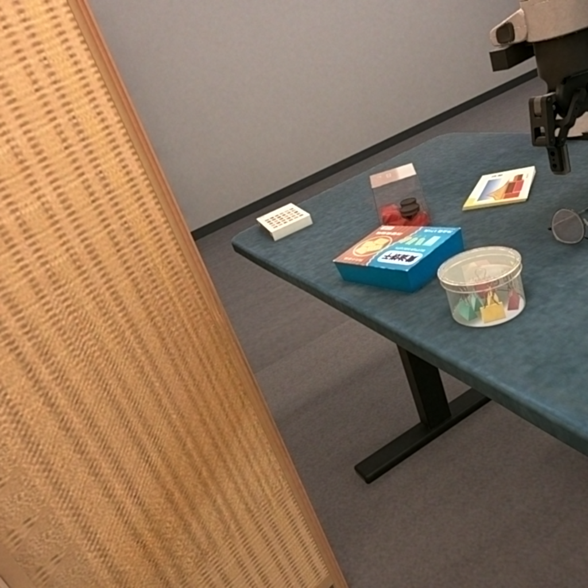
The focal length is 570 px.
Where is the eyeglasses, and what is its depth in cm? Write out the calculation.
Position in the image: (573, 227)
Opposite edges: (567, 208), (567, 244)
Size in the image = 244 - 208 = 36 px
Real size ~ 5.0 cm
Distance = focal length * real size / size in the image = 570 * 5.0 / 36 = 79.2 cm
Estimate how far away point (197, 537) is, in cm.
104.6
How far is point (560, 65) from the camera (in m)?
0.658
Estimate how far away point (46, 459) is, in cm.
86.7
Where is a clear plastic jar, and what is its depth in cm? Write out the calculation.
Position in the image: (471, 304)
Opposite edges: (451, 310), (524, 295)
Size in the image = sqrt((524 - 451)**2 + (310 - 295)**2) = 75 px
Real size ~ 8.7 cm
Distance = focal length * real size / size in the image = 570 * 8.7 / 75 = 66.1 cm
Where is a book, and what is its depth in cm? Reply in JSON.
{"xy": [497, 192], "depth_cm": 103.4}
